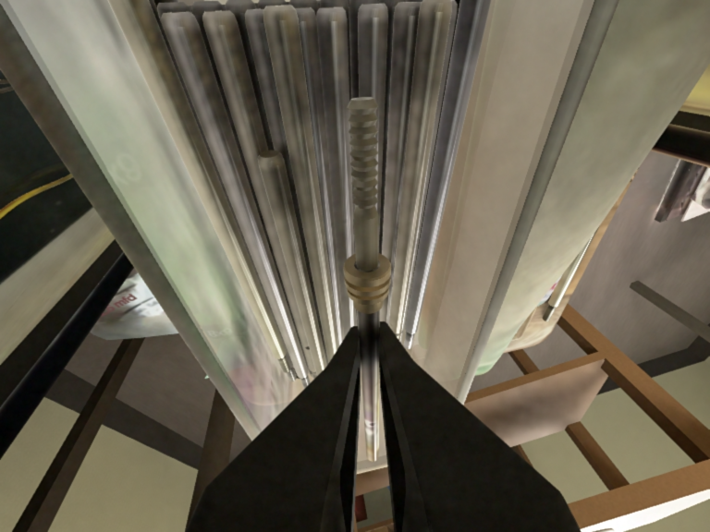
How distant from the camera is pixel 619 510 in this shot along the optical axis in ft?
1.311

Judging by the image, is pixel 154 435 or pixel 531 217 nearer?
pixel 531 217

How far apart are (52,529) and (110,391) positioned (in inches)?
28.31

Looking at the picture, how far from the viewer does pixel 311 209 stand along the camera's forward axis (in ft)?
0.317

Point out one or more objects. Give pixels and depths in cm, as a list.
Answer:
- silver rod (364,267): 8.3 cm

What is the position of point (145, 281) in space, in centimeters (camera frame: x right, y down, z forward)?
(-5.4, 0.4, 7.2)

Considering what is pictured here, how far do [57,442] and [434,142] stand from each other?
5.136 ft

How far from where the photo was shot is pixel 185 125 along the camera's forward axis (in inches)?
3.10

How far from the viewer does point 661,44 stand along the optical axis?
0.324 ft

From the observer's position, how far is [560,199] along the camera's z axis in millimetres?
131

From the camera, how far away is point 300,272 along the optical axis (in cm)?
11.7

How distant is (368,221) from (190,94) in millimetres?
58

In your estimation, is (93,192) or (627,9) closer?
(93,192)

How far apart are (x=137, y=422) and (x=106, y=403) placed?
2.864ft

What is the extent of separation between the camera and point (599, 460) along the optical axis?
776 millimetres

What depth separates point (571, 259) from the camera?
0.547 feet

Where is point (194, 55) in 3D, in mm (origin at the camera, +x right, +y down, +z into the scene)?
(-40, -52, 69)

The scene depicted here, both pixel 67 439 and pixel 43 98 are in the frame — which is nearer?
pixel 43 98
